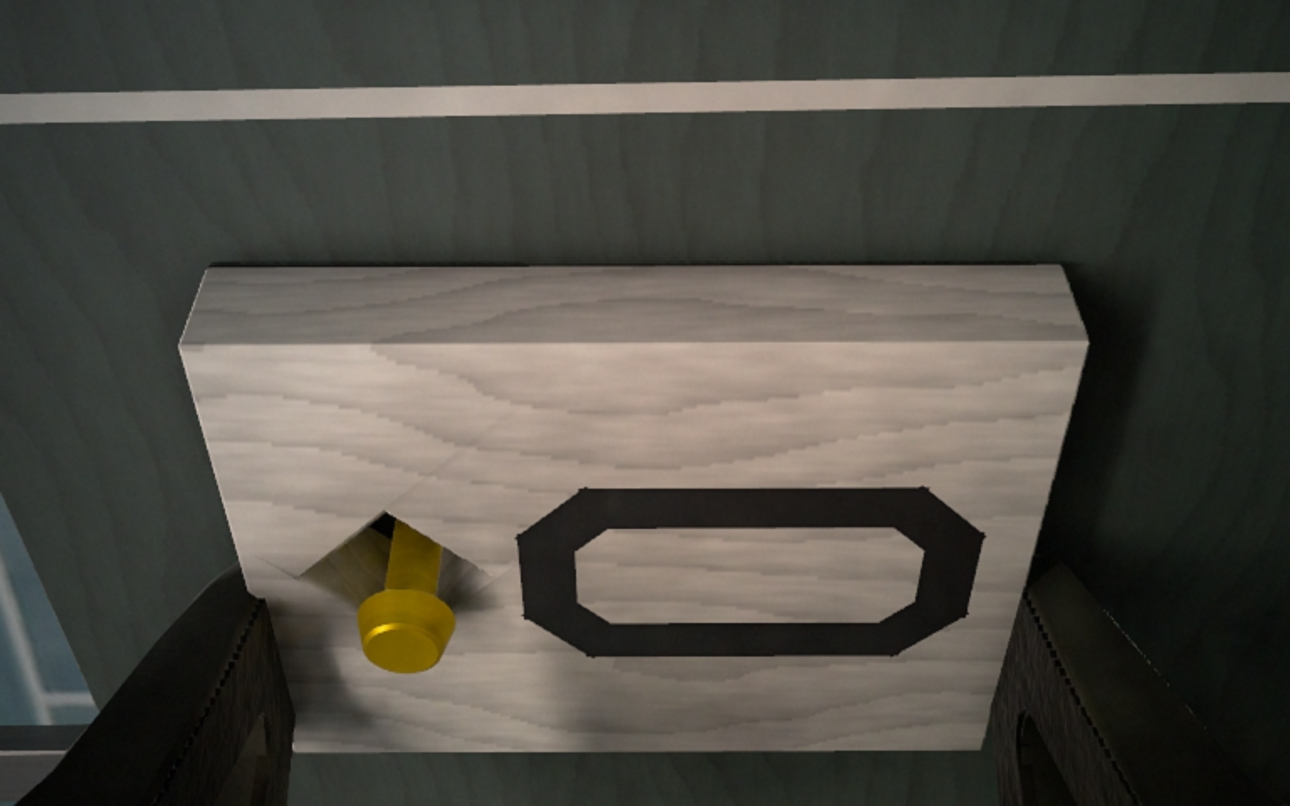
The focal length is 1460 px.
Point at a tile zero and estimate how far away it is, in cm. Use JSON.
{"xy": [780, 598], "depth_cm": 12.6}
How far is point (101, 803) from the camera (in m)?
0.099
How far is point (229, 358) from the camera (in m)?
0.107
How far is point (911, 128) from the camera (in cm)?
10.6
